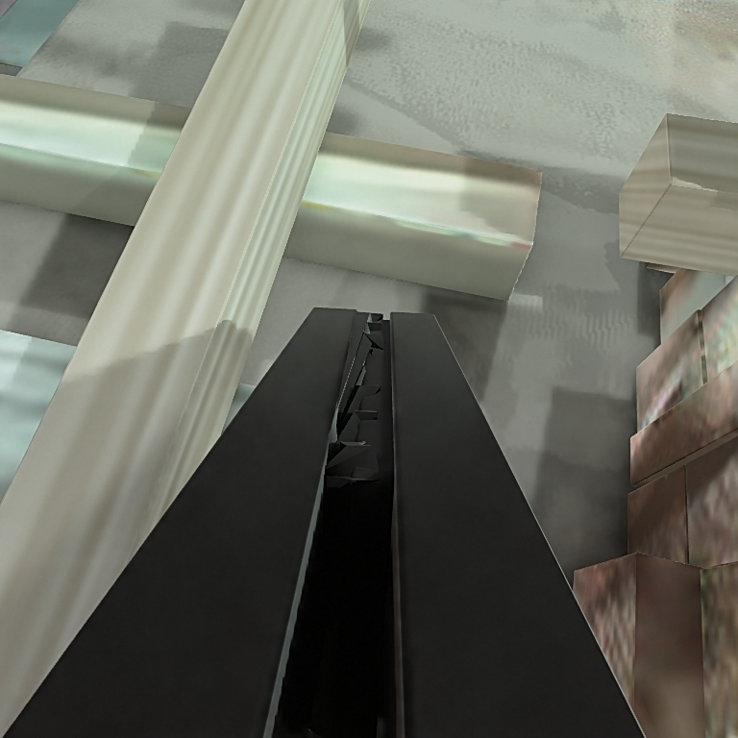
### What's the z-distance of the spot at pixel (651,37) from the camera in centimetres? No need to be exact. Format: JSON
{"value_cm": 20}

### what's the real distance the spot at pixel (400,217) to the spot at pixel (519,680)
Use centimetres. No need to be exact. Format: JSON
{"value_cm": 12}

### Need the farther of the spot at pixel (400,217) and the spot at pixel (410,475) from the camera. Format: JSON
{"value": "spot at pixel (400,217)"}

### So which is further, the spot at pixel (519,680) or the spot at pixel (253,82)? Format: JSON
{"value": "spot at pixel (253,82)"}

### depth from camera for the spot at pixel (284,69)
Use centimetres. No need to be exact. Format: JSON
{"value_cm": 12}

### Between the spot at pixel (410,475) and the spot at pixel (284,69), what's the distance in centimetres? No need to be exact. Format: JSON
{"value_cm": 11}

